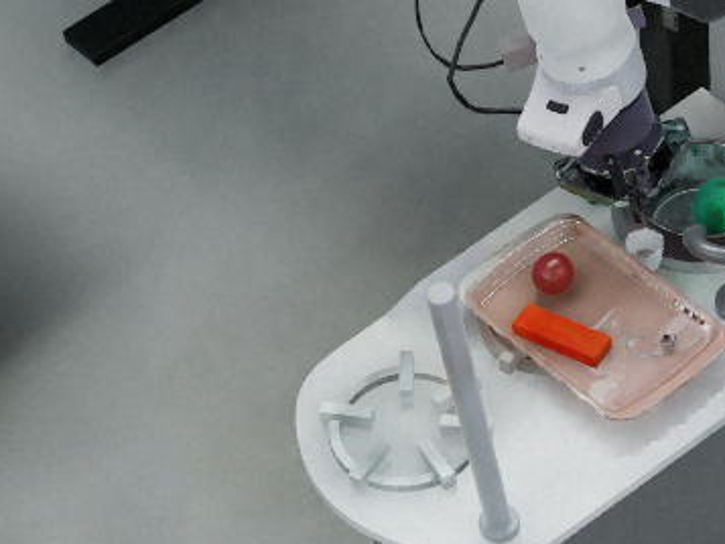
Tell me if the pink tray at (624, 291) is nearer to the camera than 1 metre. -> No.
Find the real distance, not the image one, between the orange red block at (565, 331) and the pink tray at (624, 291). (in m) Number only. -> 0.08
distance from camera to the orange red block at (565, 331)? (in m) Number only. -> 2.54
